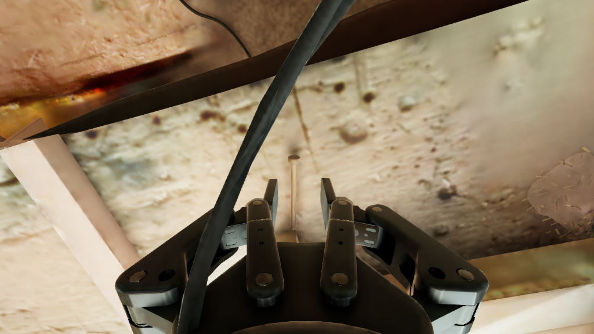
The surface at (165, 160) relative to the end effector axis, up/down, as seen from the wrist camera? (in centimeters) Roughly is fine. 2 cm up
Looking at this frame, how far are the fingertips from the surface at (268, 164)? (in centimeters) Roughly is fine. 3 cm
Measure how far the surface at (12, 286) is from the gripper's fingertips. (in centimeters) Roughly is fine. 31 cm
Find the left/right offset of the surface at (165, 160) relative to the tips of the gripper. (in centimeters) Roughly is fine. 11 cm to the left
